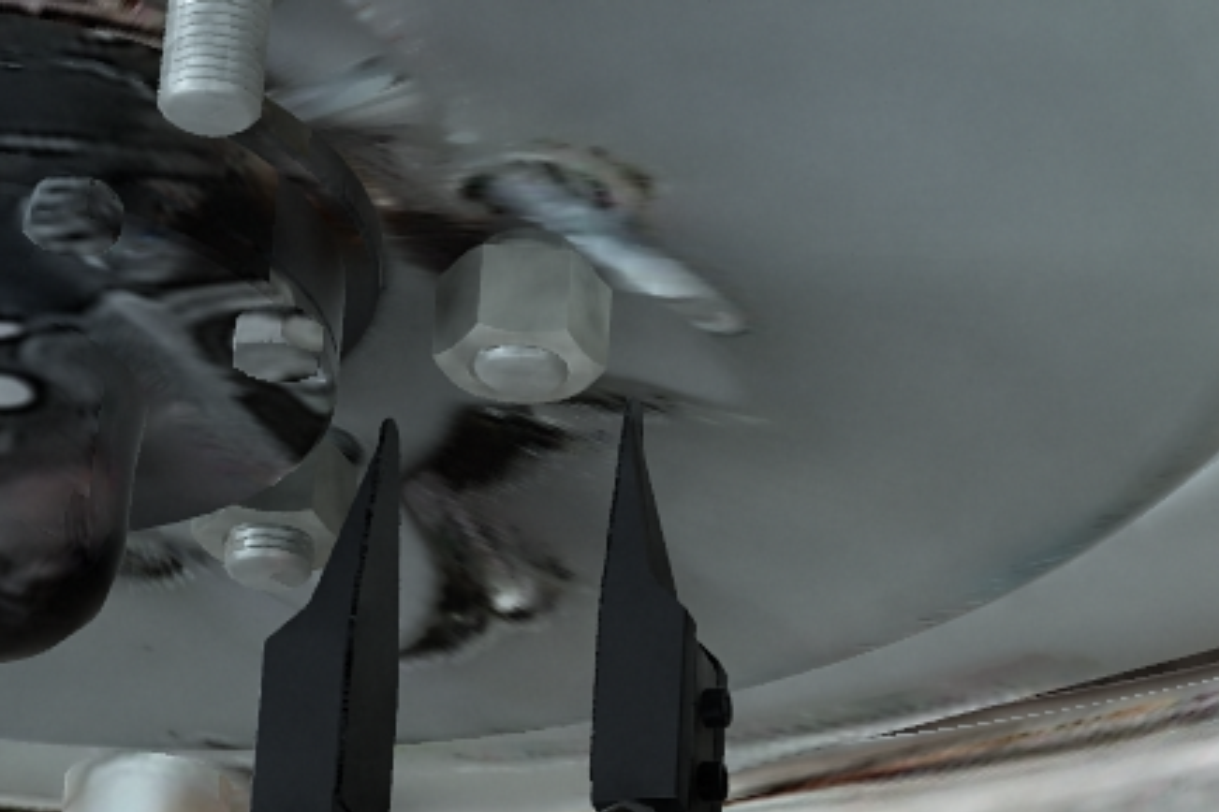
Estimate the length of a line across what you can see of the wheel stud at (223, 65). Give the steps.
Physical span ~ 1.2 cm
Endpoints: (163, 58), (263, 71)
Span in the image = sqrt((263 - 163)**2 + (71 - 58)**2) = 101 px
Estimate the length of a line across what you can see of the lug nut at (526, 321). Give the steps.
Physical span ~ 2.2 cm
Endpoints: (435, 316), (608, 326)
Span in the image = sqrt((608 - 435)**2 + (326 - 316)**2) = 173 px
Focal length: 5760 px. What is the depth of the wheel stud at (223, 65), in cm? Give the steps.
Distance = focal length * physical span / span in the image = 5760 * 1.2 / 101 = 68.4 cm
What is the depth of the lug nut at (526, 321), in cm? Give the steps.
Distance = focal length * physical span / span in the image = 5760 * 2.2 / 173 = 73.2 cm
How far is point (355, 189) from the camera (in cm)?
73.1
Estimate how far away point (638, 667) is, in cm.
70.8
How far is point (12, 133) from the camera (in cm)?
70.1
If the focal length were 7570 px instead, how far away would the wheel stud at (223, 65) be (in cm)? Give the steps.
Distance = focal length * physical span / span in the image = 7570 * 1.2 / 101 = 89.9 cm
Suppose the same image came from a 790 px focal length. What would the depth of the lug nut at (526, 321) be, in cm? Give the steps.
Distance = focal length * physical span / span in the image = 790 * 2.2 / 173 = 10.0 cm
